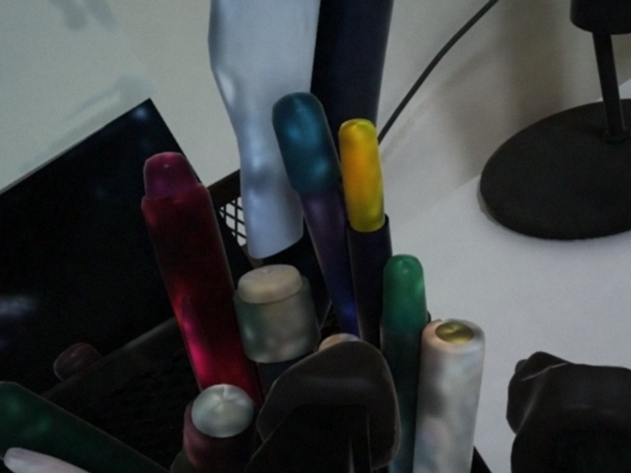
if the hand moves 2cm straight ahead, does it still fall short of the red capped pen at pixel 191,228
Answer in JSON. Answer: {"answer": false}
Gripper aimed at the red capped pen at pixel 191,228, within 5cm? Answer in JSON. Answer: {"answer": true}
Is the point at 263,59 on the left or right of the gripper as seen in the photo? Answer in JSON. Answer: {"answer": "left"}
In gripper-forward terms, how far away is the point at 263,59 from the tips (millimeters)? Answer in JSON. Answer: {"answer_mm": 15}
